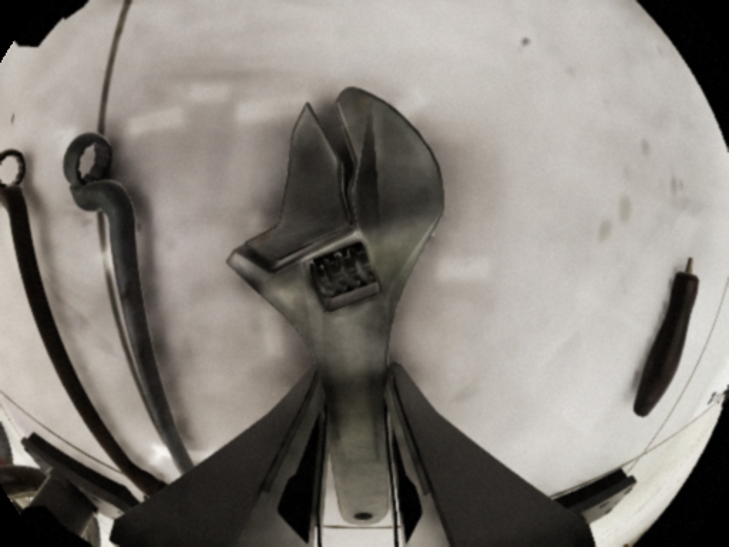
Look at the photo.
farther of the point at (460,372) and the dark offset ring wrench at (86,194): the point at (460,372)
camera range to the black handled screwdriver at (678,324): 3.4 inches
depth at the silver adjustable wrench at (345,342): 3.2 inches
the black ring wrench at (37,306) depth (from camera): 2.9 inches
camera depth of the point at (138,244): 3.2 inches
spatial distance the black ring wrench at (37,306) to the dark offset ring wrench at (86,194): 3.1 inches
